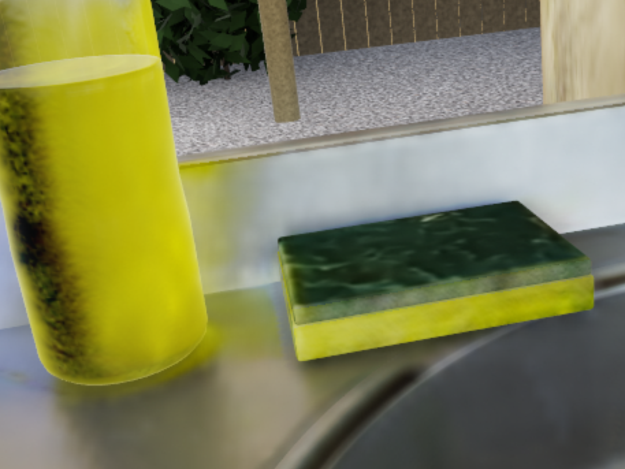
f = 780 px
Question: Let me know the depth of the yellow dish soap bottle near 99,71.
Answer: about 222 millimeters

Question: Give me the direct distance from pixel 320,438 to the yellow dish soap bottle near 99,71.
Answer: about 119 millimeters

Question: Can you tell how far pixel 420,413 is from the camera?
Answer: about 247 millimeters

Question: Range to pixel 568,189?
Answer: about 328 millimeters

Question: Depth estimate for pixel 255,159, please.
Answer: about 310 millimeters

